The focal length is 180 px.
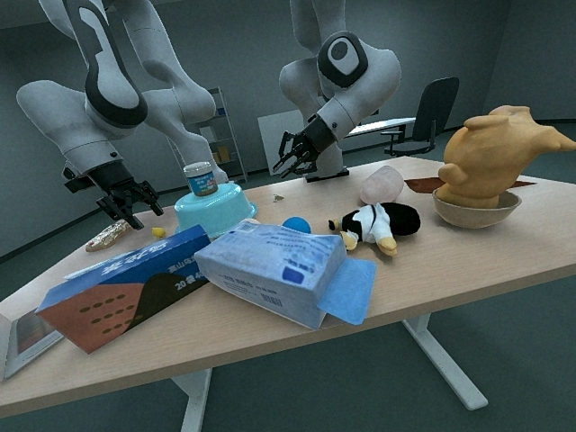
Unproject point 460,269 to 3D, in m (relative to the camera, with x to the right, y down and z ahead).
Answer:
(0.248, 0.077, 0.260)

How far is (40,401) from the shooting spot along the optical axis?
0.711 ft

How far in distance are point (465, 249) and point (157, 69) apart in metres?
0.92

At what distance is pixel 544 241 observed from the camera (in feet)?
0.91

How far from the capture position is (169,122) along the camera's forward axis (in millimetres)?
603

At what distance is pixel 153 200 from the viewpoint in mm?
529

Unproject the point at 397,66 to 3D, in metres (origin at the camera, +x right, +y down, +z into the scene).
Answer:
(0.215, -0.294, 0.354)

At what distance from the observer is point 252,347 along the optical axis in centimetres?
22.1

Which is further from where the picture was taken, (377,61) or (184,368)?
(377,61)

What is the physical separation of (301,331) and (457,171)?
0.33 metres

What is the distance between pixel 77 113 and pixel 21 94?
7.3 centimetres

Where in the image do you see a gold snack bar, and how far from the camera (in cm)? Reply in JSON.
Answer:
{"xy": [109, 238], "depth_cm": 53.7}

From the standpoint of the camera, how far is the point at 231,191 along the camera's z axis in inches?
19.96

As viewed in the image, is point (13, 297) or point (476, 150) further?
point (13, 297)

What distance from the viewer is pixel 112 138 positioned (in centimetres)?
47.0

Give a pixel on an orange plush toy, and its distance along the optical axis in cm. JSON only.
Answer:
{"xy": [472, 175], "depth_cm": 27.5}

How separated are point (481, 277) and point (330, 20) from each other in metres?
0.62

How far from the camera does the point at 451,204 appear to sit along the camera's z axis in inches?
12.40

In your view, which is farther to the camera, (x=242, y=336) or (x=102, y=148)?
(x=102, y=148)
